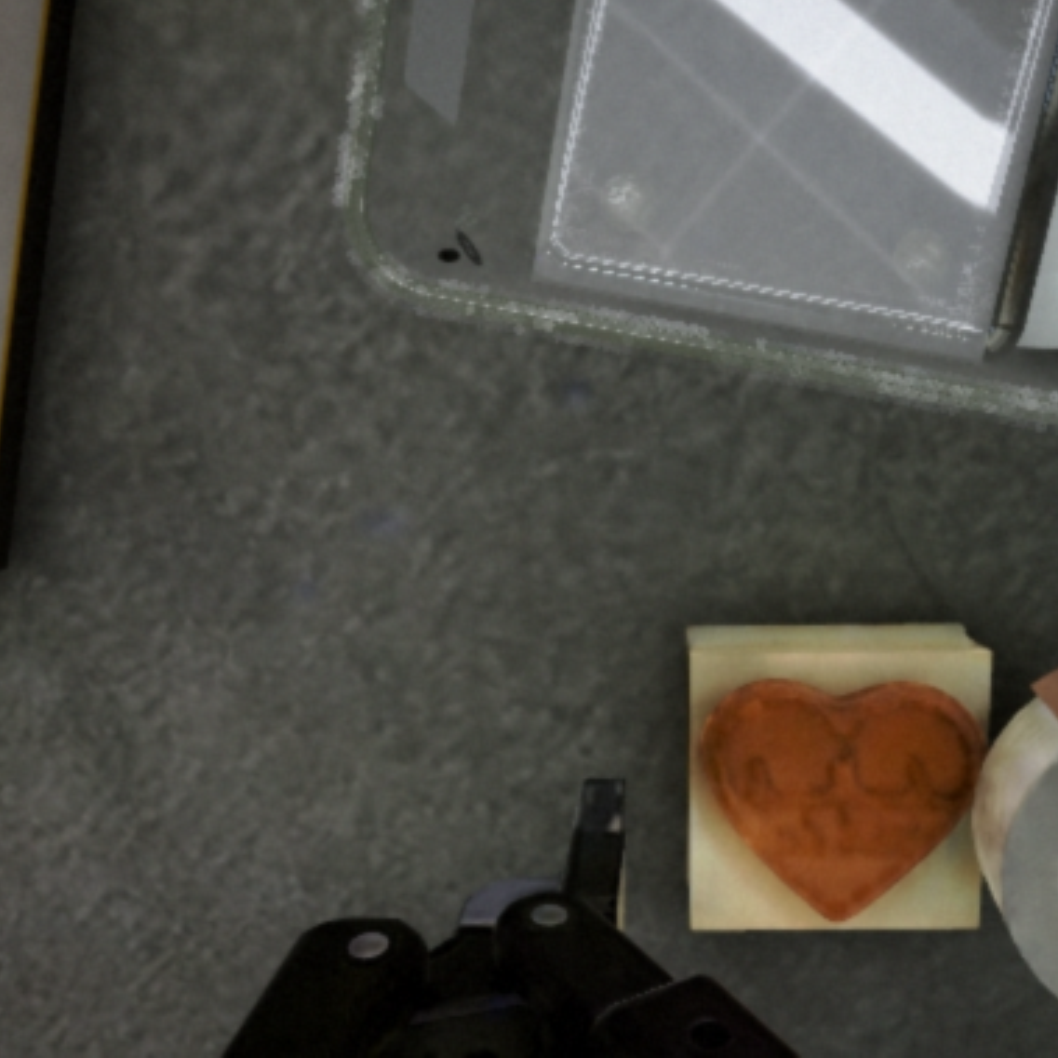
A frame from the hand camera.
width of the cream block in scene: 4.9 cm.
